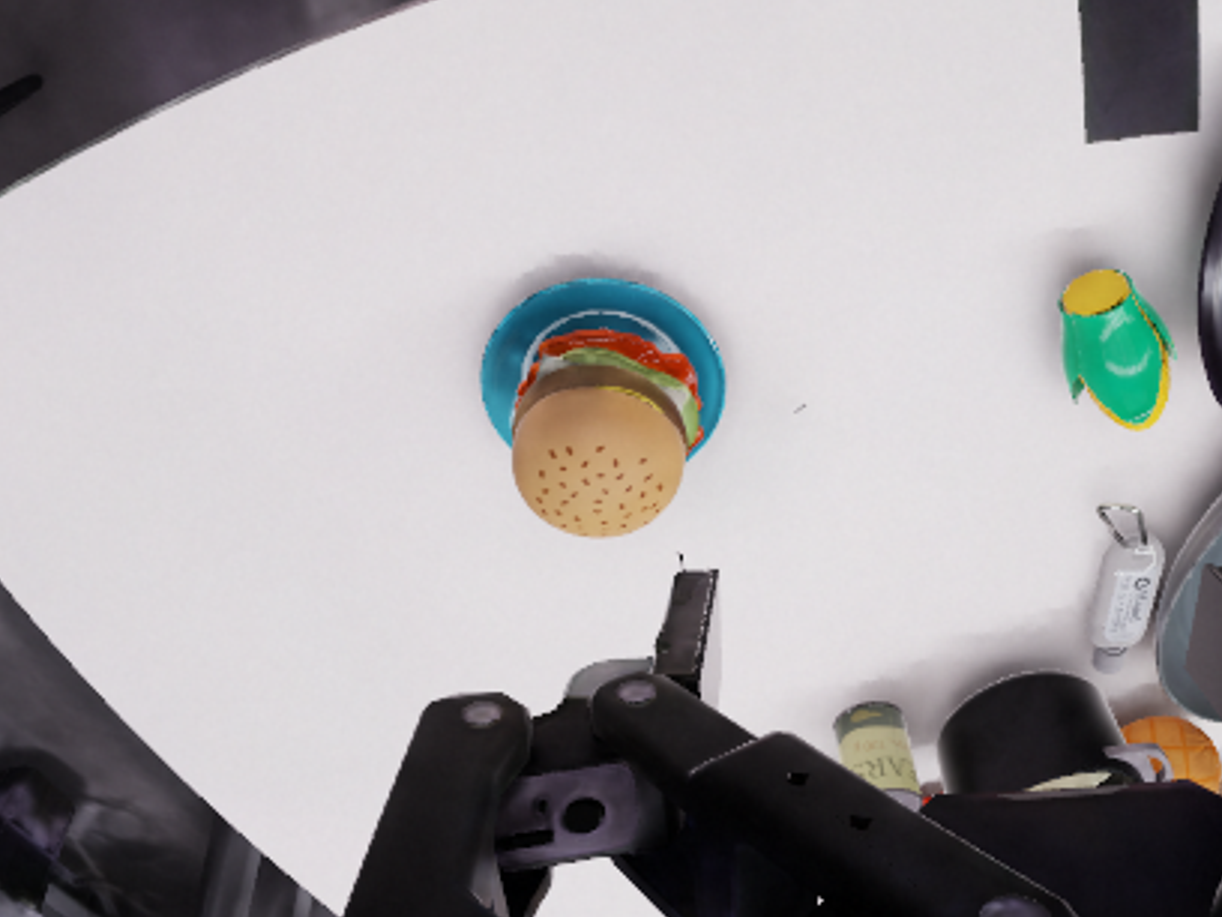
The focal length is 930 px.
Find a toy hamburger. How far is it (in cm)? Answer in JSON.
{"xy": [588, 412], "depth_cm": 31.5}
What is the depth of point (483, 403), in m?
0.367
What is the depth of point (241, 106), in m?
0.291
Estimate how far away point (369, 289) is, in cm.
34.3
